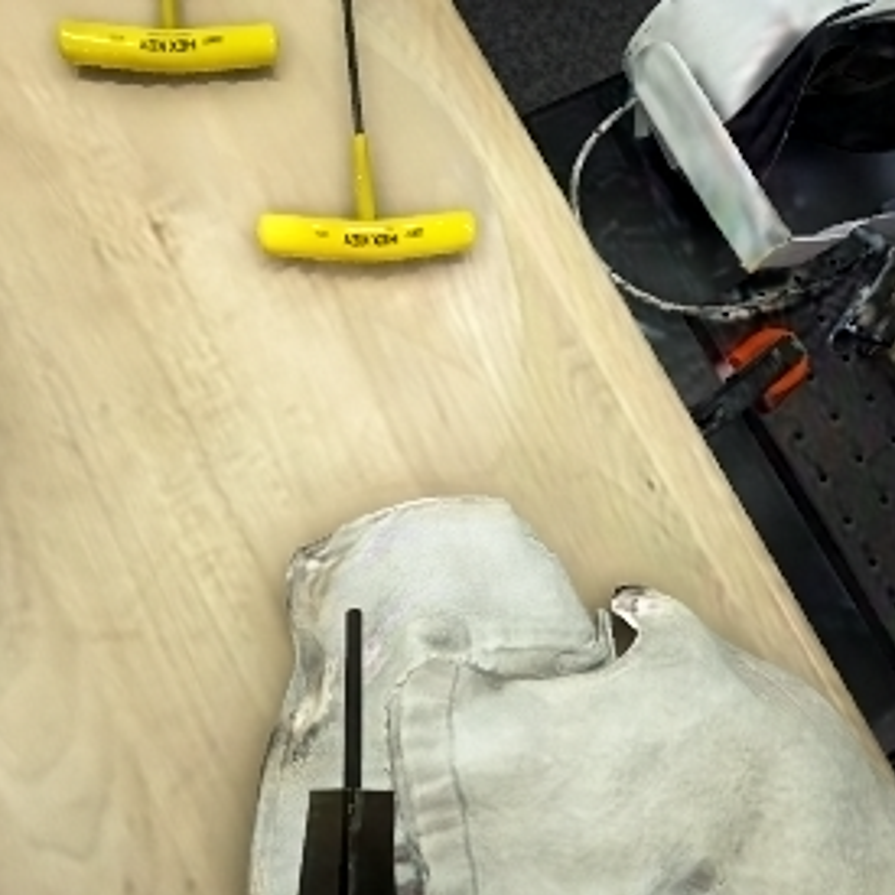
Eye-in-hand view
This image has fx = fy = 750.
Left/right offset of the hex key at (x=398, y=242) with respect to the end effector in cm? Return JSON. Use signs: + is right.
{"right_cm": 1.5}
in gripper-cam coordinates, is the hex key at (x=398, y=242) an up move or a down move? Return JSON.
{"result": "up"}
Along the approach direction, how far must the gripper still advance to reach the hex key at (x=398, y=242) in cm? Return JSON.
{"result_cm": 17.2}
